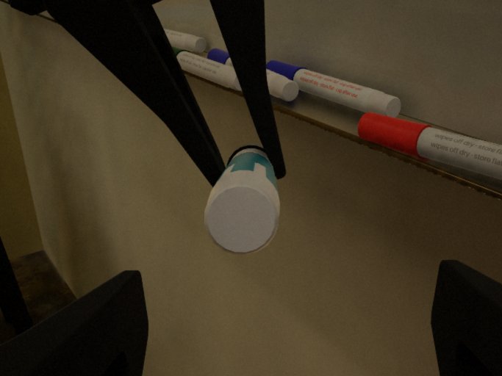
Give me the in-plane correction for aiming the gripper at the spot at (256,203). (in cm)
Move 0.6 centimetres to the left and 1.2 centimetres up to align with the spot at (256,203).

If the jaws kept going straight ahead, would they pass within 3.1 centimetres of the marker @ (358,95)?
No.

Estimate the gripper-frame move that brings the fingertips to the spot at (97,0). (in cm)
5.0 centimetres to the left, 3.6 centimetres up and 7.7 centimetres forward to reach the spot at (97,0).

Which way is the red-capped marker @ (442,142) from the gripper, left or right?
Going by the photo, right.

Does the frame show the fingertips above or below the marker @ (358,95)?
In the frame, the fingertips are below the marker @ (358,95).

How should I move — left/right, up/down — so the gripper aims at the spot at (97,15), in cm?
It needs 5.0 centimetres to the left and 3.2 centimetres up.

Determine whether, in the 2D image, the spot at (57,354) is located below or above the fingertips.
In the 2D image, the spot at (57,354) is below the fingertips.

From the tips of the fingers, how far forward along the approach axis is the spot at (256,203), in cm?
About 1.3 centimetres.

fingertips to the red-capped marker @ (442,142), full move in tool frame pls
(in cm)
The hand-frame displacement from the fingertips to the red-capped marker @ (442,142) is 7.9 centimetres to the right, 5.2 centimetres down and 18.5 centimetres forward.

